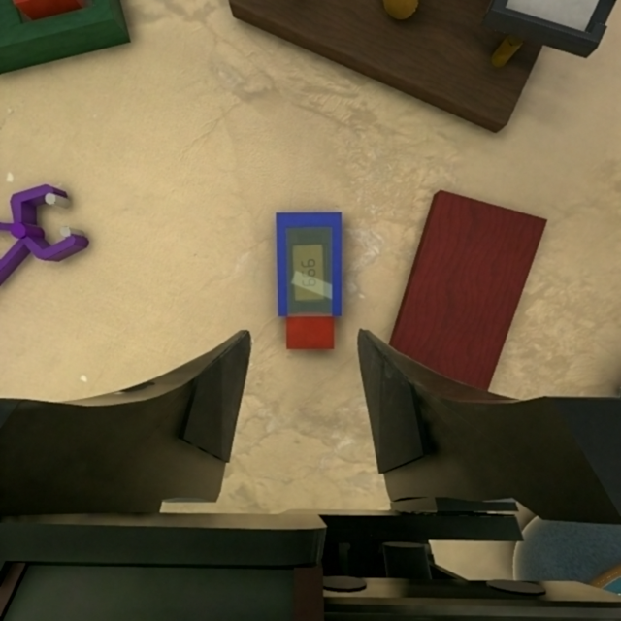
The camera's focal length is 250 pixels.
Can you tell me which is farther away, the point at (105, 109) or the point at (607, 568)? Return JSON.
Answer: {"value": "point at (105, 109)"}
Can you tell me which is farther away, the point at (28, 432) or the sleeve at pixel (310, 276)? Return JSON.
Answer: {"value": "sleeve at pixel (310, 276)"}
Distance of the point at (147, 70) from the lens in m? Return JSON.
Answer: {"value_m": 0.189}
What's the z-distance of the point at (239, 106) from the camera in m? Return JSON.
Answer: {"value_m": 0.191}
what's the real distance the point at (607, 568) to the sleeve at pixel (310, 276)
Use m. Return JSON.
Answer: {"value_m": 0.258}
